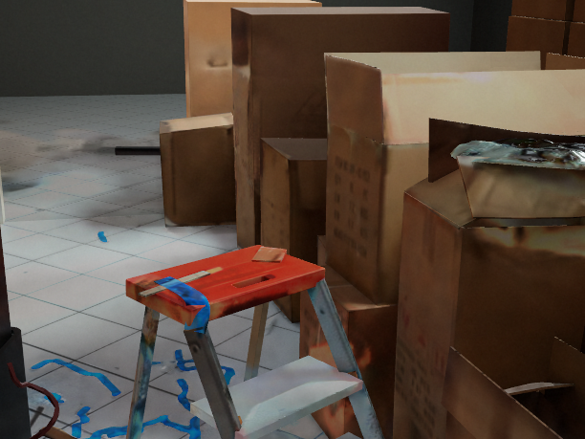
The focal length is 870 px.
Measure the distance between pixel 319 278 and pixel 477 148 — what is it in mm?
445

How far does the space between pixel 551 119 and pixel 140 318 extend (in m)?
1.62

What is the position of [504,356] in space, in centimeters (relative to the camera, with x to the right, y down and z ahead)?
(38.1, 24.6, 154.0)

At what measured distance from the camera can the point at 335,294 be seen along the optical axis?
221.4cm

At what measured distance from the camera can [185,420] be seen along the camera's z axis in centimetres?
239.0

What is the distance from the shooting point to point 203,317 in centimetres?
155.5

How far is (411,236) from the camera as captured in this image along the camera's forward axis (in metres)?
1.66

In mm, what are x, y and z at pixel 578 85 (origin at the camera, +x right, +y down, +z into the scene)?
(745, -346, 2262)

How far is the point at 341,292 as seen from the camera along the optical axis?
222.9cm

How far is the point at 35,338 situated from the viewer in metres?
2.93

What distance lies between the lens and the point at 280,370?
1829mm

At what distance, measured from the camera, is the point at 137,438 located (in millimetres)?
1784

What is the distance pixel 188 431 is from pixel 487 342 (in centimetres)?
107.5
